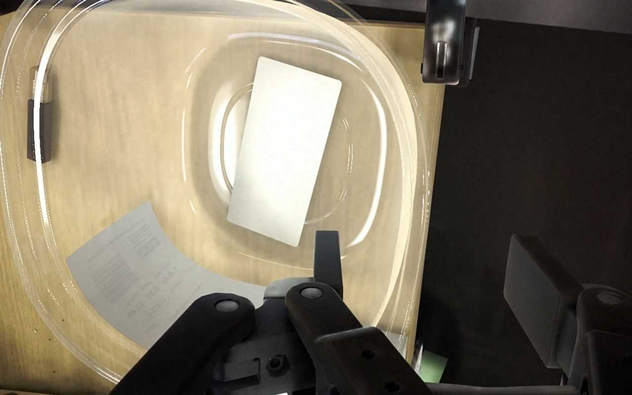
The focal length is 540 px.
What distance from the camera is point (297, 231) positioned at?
1.032 feet

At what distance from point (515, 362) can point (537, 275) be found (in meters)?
1.084

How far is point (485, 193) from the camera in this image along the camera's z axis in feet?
3.358

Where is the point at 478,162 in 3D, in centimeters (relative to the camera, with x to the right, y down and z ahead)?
(30.4, -6.5, 100.9)

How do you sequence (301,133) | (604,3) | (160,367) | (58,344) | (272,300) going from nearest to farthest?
(160,367)
(272,300)
(604,3)
(301,133)
(58,344)

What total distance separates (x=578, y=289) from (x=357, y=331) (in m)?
0.063

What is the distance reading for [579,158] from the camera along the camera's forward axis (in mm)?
951

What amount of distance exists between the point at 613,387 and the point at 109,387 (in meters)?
0.406

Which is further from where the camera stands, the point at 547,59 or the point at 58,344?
the point at 547,59

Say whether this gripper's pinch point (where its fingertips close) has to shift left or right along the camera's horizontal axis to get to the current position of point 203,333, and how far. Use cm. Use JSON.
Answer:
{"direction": "left", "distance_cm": 5.5}

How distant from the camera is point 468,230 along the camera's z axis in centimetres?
105.8

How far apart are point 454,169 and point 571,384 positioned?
94.4 cm

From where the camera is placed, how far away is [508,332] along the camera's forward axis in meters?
1.098

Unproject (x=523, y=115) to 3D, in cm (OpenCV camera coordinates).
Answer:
(36.9, -14.5, 95.8)

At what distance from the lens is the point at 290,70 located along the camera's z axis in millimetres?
285

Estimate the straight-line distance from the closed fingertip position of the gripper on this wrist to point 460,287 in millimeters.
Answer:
982

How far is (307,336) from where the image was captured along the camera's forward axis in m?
0.106

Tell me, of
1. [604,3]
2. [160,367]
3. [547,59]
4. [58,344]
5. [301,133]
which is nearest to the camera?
[160,367]

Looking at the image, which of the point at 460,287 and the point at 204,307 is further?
the point at 460,287

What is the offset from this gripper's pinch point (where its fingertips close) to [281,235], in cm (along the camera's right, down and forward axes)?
(-5.3, 0.4, 15.0)

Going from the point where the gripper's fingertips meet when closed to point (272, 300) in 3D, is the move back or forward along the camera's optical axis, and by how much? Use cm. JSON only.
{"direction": "back", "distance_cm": 4.2}

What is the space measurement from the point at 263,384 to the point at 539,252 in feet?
0.274

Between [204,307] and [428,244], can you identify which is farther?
[428,244]

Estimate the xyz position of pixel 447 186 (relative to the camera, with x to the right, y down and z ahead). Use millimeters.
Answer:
(254, -21, 1043)

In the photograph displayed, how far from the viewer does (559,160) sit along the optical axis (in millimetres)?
963

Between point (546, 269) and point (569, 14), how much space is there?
0.159 m

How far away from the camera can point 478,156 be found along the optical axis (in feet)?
3.300
